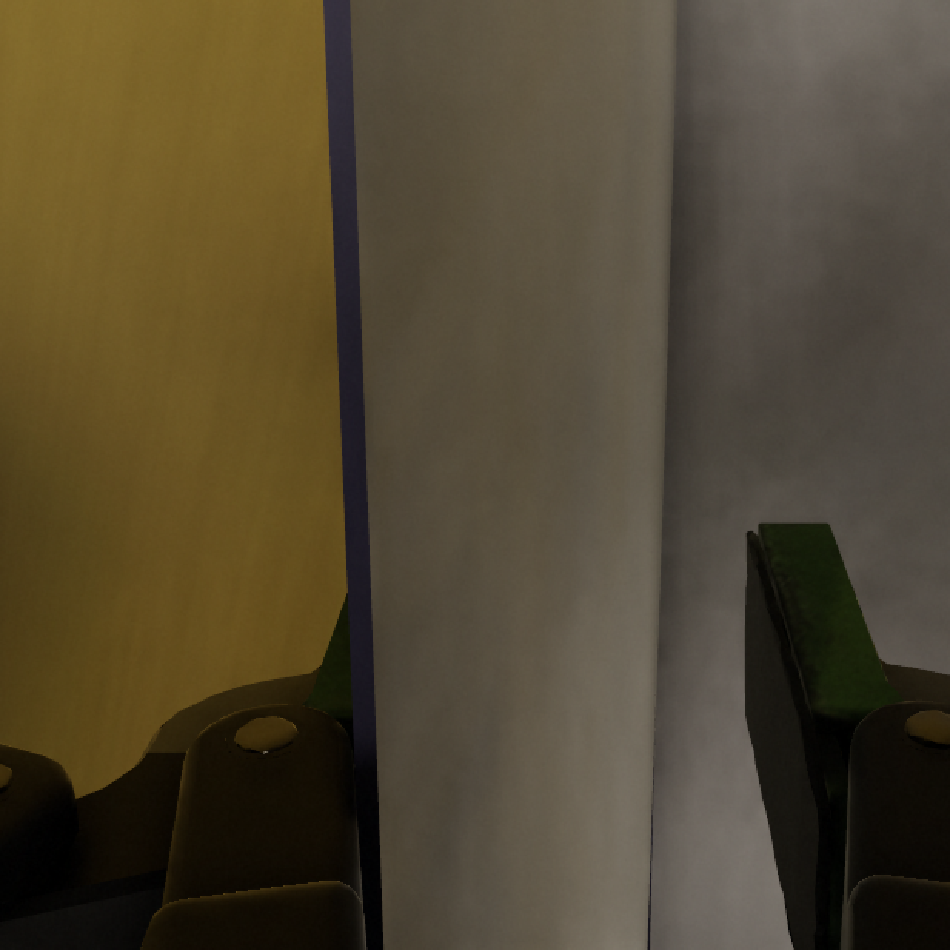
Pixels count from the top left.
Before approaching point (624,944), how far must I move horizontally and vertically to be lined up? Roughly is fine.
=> right: 1 cm / down: 10 cm
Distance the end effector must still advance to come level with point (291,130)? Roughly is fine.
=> 12 cm
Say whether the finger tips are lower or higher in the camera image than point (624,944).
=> higher
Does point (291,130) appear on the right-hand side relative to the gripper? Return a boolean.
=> false
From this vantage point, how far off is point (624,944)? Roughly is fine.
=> 23 cm
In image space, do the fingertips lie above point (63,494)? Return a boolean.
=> false
